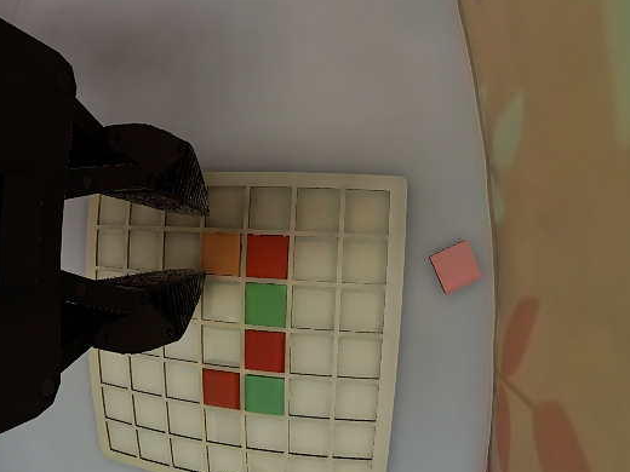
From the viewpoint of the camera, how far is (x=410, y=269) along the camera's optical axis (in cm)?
22.0

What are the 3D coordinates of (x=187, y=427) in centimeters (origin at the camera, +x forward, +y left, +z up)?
(23.0, 9.1, -13.2)

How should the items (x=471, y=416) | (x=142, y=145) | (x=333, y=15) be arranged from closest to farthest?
(x=142, y=145), (x=471, y=416), (x=333, y=15)

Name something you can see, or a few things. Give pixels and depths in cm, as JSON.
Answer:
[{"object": "cream grid board", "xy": [337, 327], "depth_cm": 21.9}, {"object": "orange tile", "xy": [227, 257], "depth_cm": 22.7}, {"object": "red tile", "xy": [261, 349], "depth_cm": 22.2}, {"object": "green tile", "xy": [273, 389], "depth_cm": 22.0}]

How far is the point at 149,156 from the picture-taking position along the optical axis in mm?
127

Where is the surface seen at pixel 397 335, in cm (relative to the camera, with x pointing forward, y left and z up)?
(21.4, -4.9, -5.9)

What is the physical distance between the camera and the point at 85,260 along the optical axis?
246 millimetres

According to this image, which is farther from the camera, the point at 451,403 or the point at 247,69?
the point at 247,69

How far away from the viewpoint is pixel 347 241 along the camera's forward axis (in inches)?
8.76

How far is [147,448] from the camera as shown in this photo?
233mm

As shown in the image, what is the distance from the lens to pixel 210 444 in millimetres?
225

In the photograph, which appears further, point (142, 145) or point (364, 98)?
point (364, 98)

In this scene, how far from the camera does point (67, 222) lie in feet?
0.820

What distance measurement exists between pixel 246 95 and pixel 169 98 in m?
0.058

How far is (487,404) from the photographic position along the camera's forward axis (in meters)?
0.210

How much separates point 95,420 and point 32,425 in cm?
9.2

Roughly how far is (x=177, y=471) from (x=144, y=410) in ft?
0.168

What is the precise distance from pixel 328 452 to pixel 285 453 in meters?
0.029
